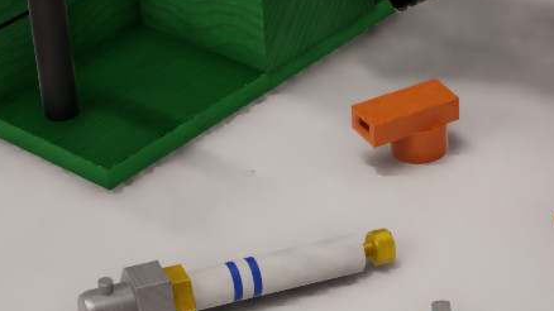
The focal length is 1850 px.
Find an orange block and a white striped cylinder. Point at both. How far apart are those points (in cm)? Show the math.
Orange block: pixel (411, 113), depth ≈ 68.2 cm
White striped cylinder: pixel (147, 292), depth ≈ 59.9 cm
Offset in the image plane ≈ 10.6 cm
Depth offset = 68.2 − 59.9 = 8.3 cm
Distance = √(offset in the image plane² + depth offset²) = √(10.6² + 8.3²) = 13.5 cm
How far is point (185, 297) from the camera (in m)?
0.605
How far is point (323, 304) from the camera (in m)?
0.624
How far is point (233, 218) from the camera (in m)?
0.670
